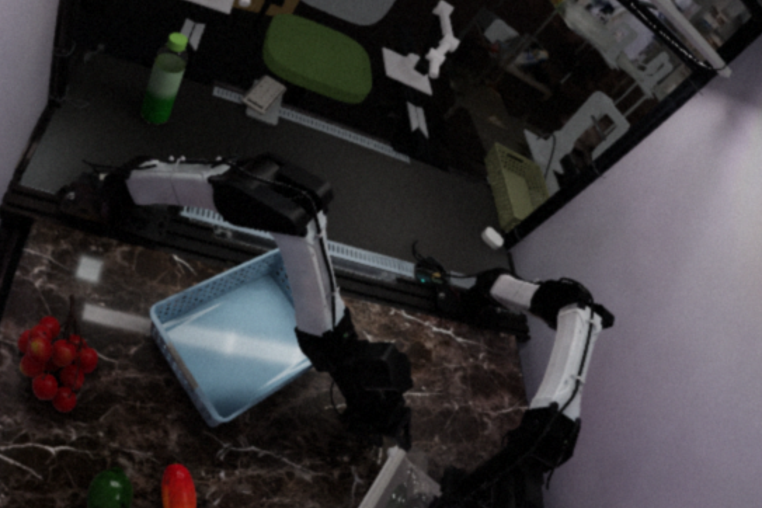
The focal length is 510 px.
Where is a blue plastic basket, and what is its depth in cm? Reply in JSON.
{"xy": [223, 351], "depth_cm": 83.9}
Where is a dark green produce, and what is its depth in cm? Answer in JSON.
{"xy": [114, 507], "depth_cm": 57.7}
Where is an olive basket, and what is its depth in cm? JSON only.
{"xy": [511, 191], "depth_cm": 155.9}
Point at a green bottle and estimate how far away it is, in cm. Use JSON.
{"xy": [157, 91], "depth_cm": 94.0}
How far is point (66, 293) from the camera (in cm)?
75.4
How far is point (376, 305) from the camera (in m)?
1.057
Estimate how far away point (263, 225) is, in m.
0.610
